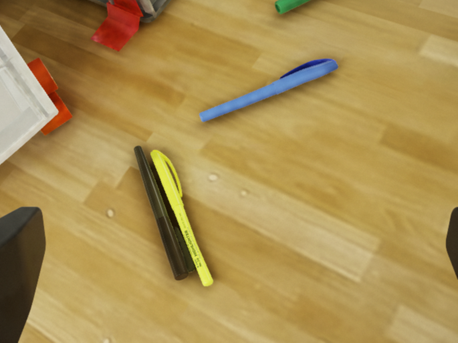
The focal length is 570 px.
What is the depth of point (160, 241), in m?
0.488
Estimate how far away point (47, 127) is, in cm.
56.0
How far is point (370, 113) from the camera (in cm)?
51.4
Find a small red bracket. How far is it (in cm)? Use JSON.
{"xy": [117, 29], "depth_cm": 62.1}
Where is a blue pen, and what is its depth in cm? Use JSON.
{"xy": [269, 89], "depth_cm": 53.4}
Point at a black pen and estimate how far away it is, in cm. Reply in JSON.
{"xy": [181, 272], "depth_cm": 45.6}
